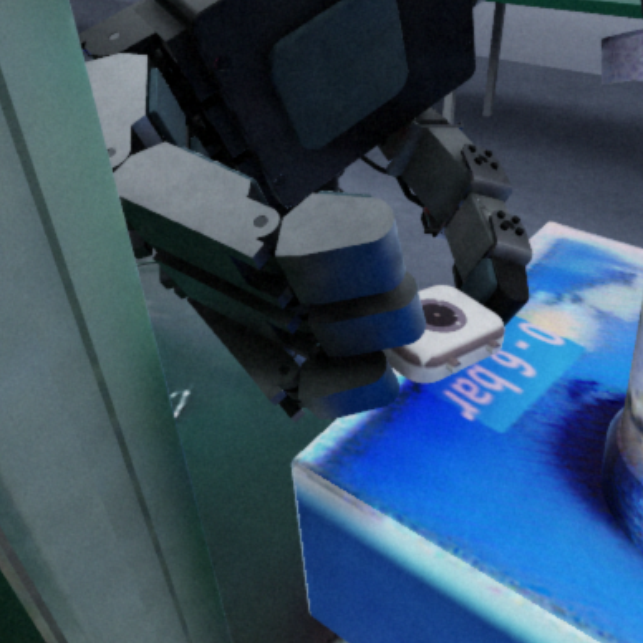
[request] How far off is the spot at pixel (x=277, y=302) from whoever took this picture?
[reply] 17.1 cm
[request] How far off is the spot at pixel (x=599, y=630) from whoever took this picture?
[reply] 16.9 cm
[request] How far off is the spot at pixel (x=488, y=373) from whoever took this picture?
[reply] 26.3 cm
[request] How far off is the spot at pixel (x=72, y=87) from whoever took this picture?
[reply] 11.0 cm
